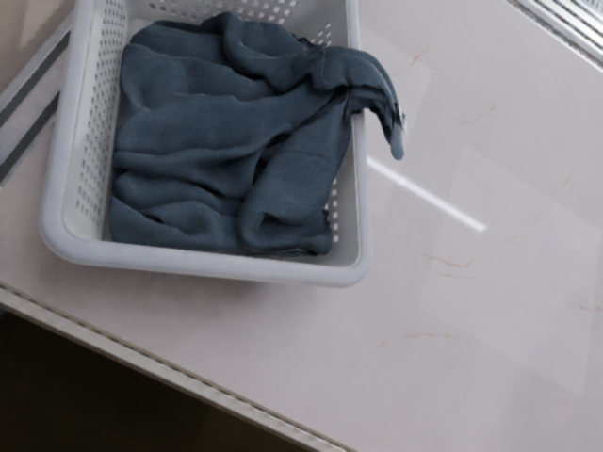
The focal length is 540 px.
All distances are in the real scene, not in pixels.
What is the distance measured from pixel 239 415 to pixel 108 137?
0.28 meters

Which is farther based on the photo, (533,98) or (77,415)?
(77,415)

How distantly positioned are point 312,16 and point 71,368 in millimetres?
916

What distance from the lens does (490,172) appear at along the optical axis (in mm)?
705

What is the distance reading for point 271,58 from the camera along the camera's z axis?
524mm

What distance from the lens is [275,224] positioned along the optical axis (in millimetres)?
484

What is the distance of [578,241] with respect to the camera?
72.6cm

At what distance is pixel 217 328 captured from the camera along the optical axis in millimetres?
502

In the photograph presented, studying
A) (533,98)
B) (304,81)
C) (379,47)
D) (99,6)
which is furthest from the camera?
(533,98)

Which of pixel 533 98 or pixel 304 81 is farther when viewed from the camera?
pixel 533 98

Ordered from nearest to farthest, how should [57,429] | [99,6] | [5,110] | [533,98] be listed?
[99,6] < [5,110] < [533,98] < [57,429]

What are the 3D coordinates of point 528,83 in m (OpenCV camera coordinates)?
(0.331, -0.208, 0.794)

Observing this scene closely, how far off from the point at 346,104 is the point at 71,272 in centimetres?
28.0

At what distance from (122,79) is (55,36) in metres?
0.16

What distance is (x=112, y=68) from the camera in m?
0.50

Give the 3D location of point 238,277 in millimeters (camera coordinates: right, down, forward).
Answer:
(-47, 39, 410)

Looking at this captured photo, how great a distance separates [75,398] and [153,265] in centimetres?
89.6

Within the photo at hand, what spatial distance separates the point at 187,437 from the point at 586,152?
3.154 ft

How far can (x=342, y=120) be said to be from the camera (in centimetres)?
47.9

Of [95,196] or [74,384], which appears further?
[74,384]

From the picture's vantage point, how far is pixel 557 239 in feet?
2.34

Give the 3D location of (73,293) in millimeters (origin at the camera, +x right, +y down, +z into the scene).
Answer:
(-195, 57, 464)

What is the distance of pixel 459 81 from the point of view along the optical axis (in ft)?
2.42
